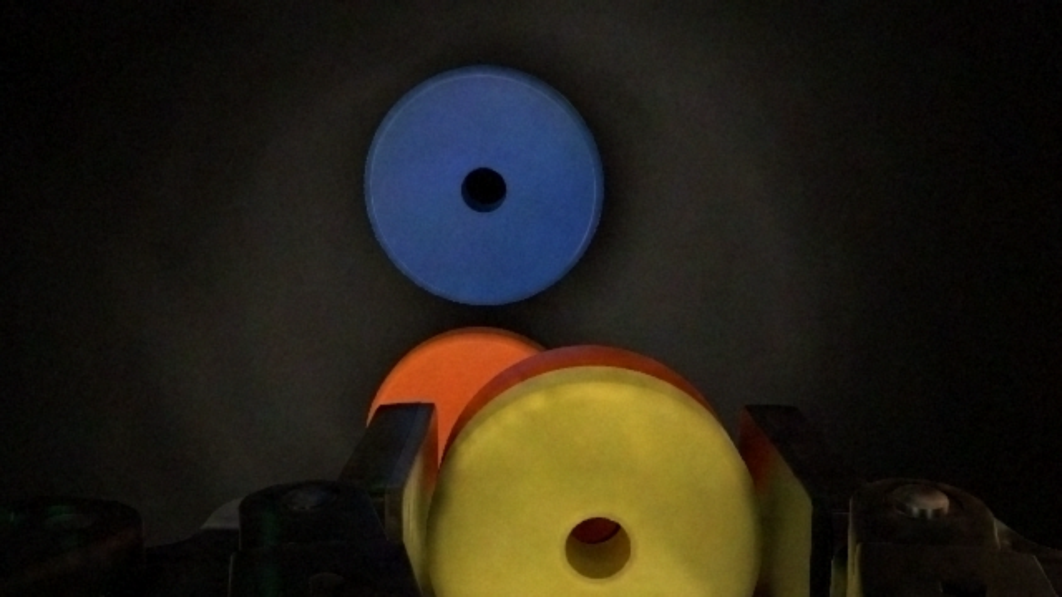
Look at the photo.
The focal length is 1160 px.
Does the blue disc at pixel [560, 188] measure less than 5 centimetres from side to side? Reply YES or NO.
YES
